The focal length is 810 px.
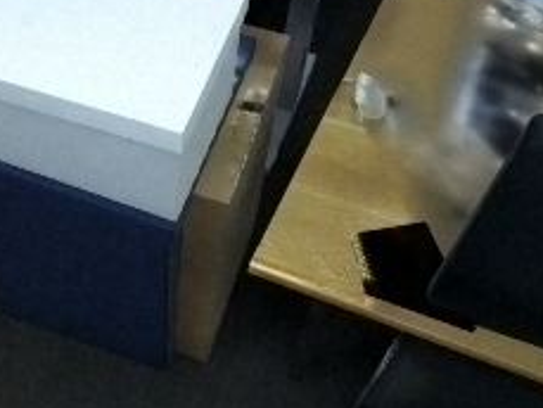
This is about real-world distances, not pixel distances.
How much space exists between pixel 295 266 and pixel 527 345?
1.243 feet

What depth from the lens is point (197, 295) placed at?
1.78 m

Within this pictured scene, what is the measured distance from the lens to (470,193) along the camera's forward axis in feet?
4.90

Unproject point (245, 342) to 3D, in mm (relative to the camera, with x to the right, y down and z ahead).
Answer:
(-68, 362, 2099)

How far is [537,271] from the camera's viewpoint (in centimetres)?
119.0

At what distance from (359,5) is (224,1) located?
1.58 metres

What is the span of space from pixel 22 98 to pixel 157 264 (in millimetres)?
455

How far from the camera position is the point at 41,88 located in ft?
3.95

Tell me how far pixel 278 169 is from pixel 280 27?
576 mm

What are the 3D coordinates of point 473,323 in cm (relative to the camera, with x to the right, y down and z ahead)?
(31.1, 19.1, 132.6)

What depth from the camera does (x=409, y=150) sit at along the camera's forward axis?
1.53 metres

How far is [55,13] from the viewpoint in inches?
50.78

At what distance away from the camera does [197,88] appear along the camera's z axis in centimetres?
123.5

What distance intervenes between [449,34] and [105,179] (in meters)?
0.77

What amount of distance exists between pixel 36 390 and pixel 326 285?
3.155 ft

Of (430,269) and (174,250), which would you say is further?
(174,250)

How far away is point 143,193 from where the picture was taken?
1364 millimetres

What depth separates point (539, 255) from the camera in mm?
1161

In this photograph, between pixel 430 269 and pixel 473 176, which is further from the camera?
pixel 473 176

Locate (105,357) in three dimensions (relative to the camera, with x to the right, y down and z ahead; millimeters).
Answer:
(-426, 394, 2025)
